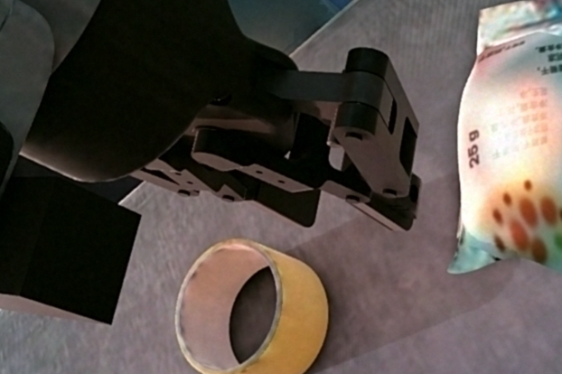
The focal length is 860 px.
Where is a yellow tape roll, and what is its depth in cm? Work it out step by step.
Position in the image: (299, 306)
Endpoints: (179, 295), (326, 332)
Span in pixels = √((326 − 179)² + (332 − 295)²) = 152 px
Physical span ≈ 9.8 cm
Distance = focal length × physical span ÷ span in pixels = 860 × 9.8 ÷ 152 = 55.4 cm
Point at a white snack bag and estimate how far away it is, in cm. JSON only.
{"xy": [518, 89], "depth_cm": 49.4}
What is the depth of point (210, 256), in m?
0.559
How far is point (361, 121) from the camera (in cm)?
23.0
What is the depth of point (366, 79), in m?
0.234
